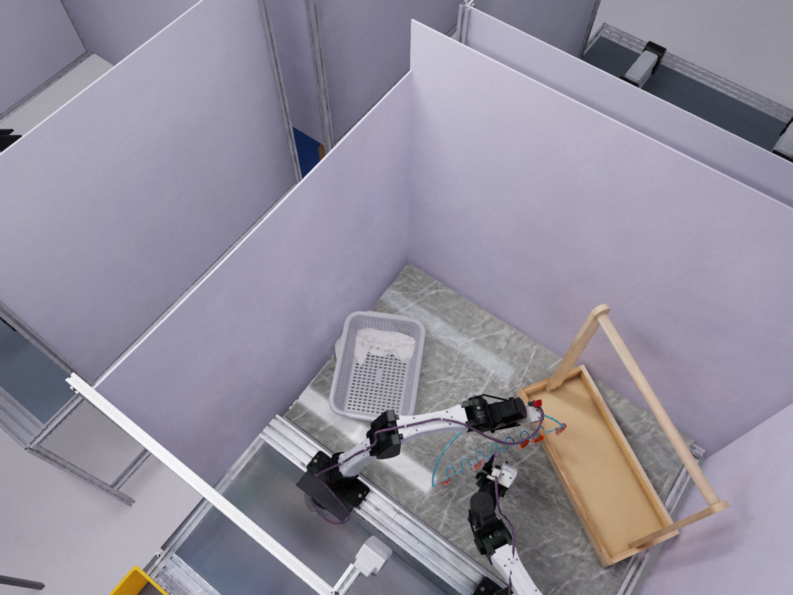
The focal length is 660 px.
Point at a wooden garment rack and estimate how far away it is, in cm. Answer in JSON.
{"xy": [604, 468], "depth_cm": 203.7}
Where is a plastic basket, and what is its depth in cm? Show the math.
Location: (404, 408)
Endpoints: (369, 421), (385, 313)
Apparent size = √((385 - 369)² + (421 - 313)²) = 109 px
Physical size ≈ 36.6 cm
Distance from the camera = focal length × physical size / apparent size = 660 × 36.6 / 109 = 221.6 cm
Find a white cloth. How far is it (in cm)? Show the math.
Location: (372, 345)
Endpoints: (354, 346), (415, 342)
Apparent size = √((415 - 354)² + (346 - 342)²) = 61 px
Physical size ≈ 20.4 cm
Distance from the camera = focal length × physical size / apparent size = 660 × 20.4 / 61 = 220.7 cm
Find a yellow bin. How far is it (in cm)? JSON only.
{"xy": [132, 584], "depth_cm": 183.5}
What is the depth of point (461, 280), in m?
2.250
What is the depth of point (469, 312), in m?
2.295
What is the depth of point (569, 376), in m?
2.149
